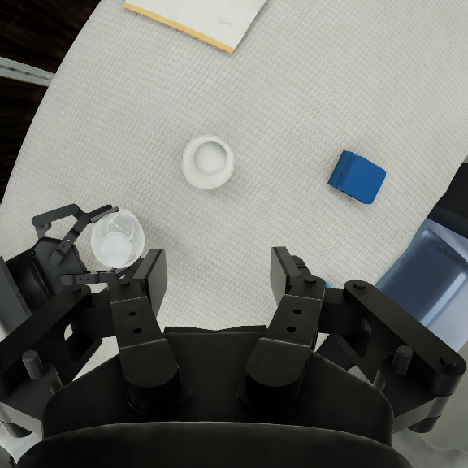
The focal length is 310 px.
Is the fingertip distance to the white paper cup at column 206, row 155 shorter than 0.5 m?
yes

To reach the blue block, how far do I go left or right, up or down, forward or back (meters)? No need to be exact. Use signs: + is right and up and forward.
(+0.19, +0.01, +0.28)

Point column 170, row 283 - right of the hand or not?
no

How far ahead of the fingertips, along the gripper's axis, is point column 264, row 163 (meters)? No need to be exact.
0.35

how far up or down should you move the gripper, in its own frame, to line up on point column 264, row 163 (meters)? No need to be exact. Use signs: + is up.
+0.02

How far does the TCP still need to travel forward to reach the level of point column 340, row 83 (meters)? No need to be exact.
0.34

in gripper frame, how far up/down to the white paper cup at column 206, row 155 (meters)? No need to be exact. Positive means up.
+0.03

